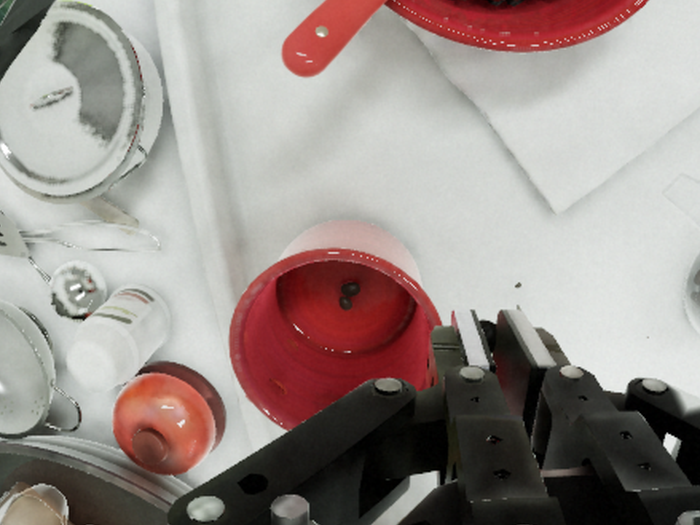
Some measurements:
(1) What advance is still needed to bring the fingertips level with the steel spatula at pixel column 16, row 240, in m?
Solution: 0.141m
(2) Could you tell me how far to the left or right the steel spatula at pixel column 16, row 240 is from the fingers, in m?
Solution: 0.248m left
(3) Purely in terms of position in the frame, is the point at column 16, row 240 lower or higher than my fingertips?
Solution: higher
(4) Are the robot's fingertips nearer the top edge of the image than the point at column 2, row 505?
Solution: yes
